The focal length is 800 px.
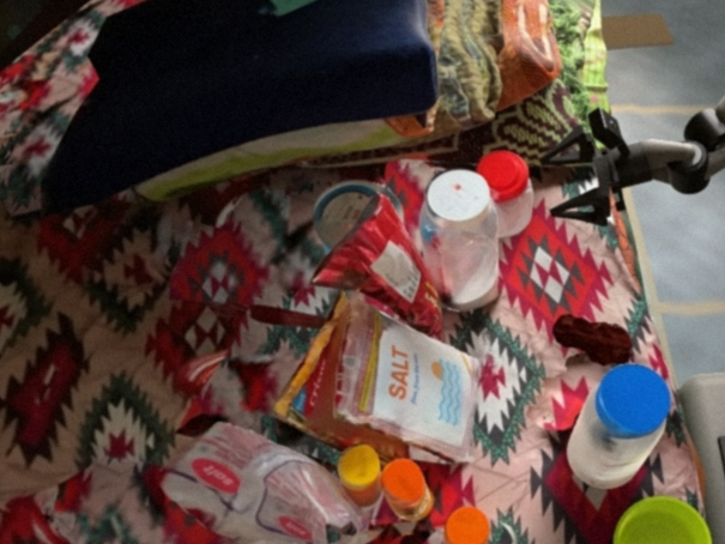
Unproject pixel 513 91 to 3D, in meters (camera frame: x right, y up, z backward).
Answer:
(0.215, 0.259, -1.108)

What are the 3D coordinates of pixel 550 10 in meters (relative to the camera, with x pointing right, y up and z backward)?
(0.303, 0.426, -1.223)

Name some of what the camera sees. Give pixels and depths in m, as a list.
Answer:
- blue-lidded whitish jar [600,459]: 0.821 m
- folded navy blanket [161,64]: 1.112 m
- folded orange blanket [525,62]: 1.080 m

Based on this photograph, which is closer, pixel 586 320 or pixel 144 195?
pixel 586 320

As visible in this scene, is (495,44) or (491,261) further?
(495,44)

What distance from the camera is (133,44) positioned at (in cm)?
113.3

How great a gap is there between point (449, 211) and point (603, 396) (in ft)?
0.94

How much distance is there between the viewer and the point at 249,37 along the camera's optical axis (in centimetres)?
105.6

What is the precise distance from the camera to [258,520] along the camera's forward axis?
31.14 inches

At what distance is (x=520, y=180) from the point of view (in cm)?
103.3

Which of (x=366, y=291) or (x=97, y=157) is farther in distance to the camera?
(x=97, y=157)

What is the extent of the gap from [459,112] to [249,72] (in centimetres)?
29.3

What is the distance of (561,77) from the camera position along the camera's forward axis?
45.80 inches

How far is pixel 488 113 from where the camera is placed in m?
1.08

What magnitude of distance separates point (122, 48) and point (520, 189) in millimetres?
625

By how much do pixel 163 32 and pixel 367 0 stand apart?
314 mm

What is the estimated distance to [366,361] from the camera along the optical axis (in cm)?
89.5

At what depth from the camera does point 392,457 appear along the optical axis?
0.92 meters
